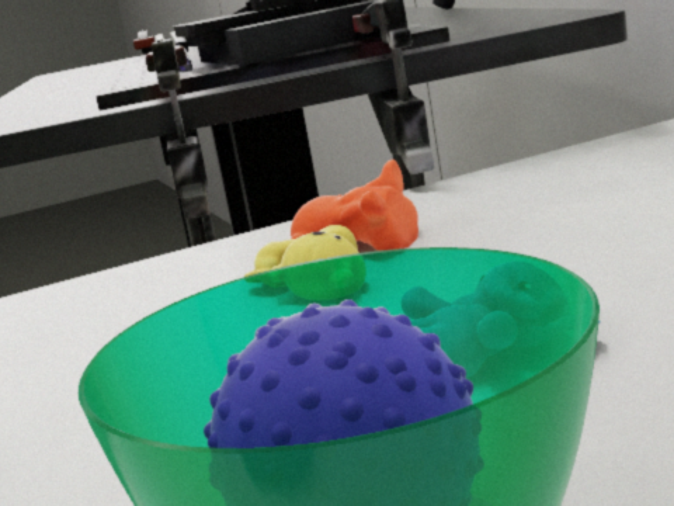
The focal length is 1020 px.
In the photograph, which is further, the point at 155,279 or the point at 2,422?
the point at 155,279

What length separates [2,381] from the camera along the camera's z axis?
1.816 feet

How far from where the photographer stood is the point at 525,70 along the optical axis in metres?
1.765

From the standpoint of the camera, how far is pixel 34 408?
0.507 m

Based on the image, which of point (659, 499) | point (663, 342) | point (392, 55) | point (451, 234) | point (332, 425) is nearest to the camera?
point (332, 425)

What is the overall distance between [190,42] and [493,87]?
1.059m

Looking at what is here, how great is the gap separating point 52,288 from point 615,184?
0.409 m

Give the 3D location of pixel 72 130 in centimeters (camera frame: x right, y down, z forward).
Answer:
(-21.0, -9.7, 80.0)

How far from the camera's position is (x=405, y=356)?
292 millimetres

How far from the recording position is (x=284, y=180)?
0.989m

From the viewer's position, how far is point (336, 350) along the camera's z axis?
28.7cm

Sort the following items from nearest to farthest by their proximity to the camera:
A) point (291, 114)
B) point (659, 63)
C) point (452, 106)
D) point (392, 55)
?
1. point (392, 55)
2. point (291, 114)
3. point (659, 63)
4. point (452, 106)

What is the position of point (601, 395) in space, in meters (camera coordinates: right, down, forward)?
(0.107, 0.058, 0.415)

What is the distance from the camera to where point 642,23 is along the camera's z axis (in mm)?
1450

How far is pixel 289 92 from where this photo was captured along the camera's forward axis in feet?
2.700

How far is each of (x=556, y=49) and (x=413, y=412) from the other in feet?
2.067

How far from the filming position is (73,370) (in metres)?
0.551

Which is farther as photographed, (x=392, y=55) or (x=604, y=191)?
(x=392, y=55)

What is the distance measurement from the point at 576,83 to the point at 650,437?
4.371 ft

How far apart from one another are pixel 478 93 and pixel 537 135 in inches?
7.90

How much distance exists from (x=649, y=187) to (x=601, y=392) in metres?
0.326

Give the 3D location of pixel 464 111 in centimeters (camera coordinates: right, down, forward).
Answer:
(25.0, -27.8, 201.2)

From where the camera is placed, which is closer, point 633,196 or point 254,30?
point 633,196
